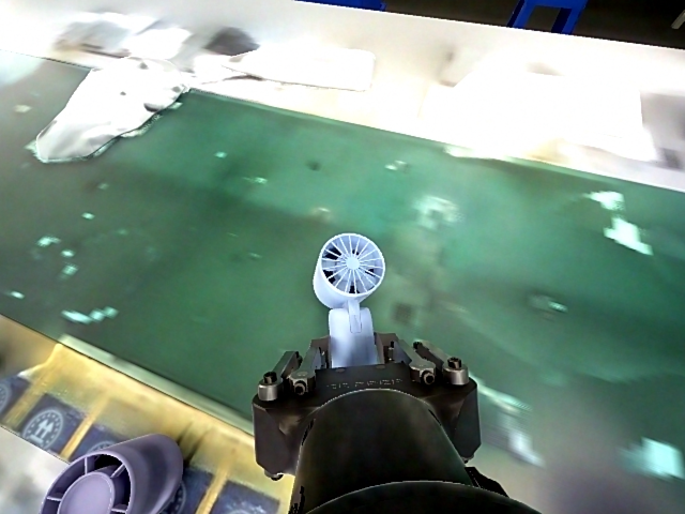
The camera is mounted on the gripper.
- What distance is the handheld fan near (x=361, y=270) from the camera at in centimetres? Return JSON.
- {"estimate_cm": 22.0}
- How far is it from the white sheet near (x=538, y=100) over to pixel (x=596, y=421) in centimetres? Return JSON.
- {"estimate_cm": 42.6}
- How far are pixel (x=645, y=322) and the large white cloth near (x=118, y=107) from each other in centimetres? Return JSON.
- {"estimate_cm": 70.1}
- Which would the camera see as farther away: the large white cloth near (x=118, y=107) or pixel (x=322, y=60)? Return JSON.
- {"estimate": "pixel (x=322, y=60)"}
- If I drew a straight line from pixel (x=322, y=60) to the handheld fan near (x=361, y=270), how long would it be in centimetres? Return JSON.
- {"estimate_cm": 43.2}
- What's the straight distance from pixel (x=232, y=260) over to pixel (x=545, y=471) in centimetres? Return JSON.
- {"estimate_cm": 33.4}
